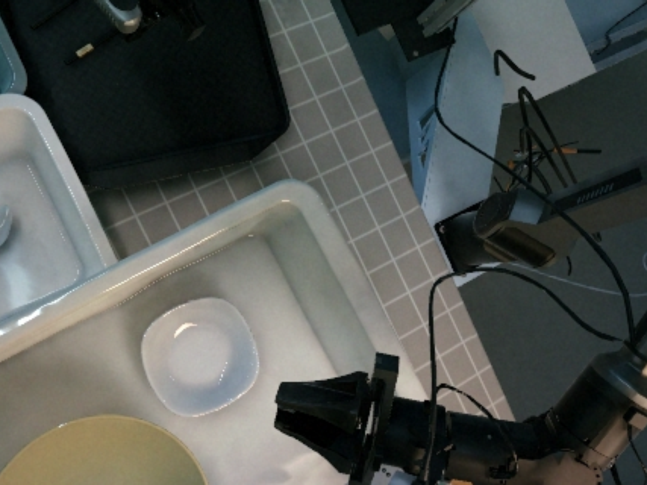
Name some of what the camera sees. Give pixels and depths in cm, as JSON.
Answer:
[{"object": "white dish", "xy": [217, 358], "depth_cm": 71.4}]

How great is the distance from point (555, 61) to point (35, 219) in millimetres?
775

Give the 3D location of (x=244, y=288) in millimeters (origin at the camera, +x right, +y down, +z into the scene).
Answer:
(-96, 56, 738)

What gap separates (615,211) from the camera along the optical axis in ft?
1.95

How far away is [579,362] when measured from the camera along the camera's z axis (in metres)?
1.79

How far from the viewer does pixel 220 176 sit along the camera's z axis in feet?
2.46

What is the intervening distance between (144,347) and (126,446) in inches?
4.17

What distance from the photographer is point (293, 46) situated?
798 mm

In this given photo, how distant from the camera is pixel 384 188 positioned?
81.9 cm

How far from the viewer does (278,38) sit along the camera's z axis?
0.79 meters

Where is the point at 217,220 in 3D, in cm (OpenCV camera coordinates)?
(-10.4, -2.2, 59.1)

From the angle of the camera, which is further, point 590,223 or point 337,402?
point 590,223

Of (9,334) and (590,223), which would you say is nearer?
(9,334)

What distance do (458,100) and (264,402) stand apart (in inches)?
19.62

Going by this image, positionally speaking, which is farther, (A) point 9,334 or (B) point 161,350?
(B) point 161,350

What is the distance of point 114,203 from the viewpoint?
707mm

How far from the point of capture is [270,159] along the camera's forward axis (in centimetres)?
77.3

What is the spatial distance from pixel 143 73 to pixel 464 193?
1.509ft
